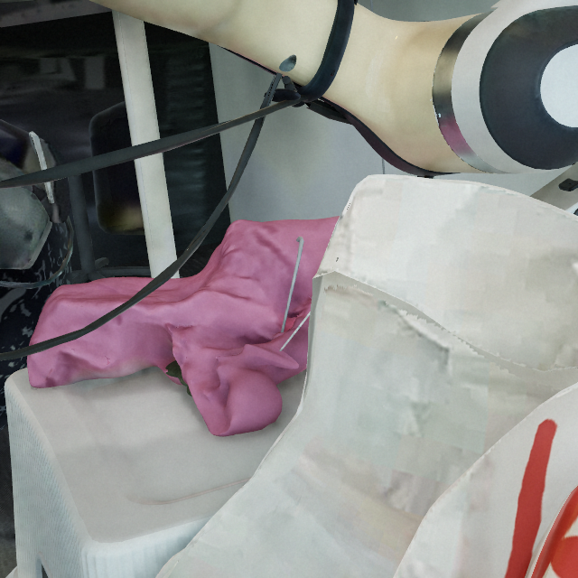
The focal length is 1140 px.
> Estimate how far from the lens the surface at (228,547) is. A rough figure will do.
Around 59 cm
> Which one's nearer, the surface at (500,197) or the surface at (377,118)?
The surface at (500,197)
> Distance of the surface at (24,486) from the lens? A rough figure will do.
Around 78 cm
> Estimate the distance between the camera and the surface at (526,379). A rough figure will do.
Around 61 cm
> Give the depth of the surface at (412,44) relative to the camera. A rough figure will do.
Around 69 cm
> Where along the depth axis is the surface at (244,29), counting from the camera? A rough figure will do.
Around 63 cm
> how far is the surface at (24,486) from the surface at (412,44) in real life
A rough figure will do.
Around 39 cm
> I need the actual distance from the surface at (377,118) to the surface at (500,197), not the on-screen one. A rough figure will do.
Around 18 cm
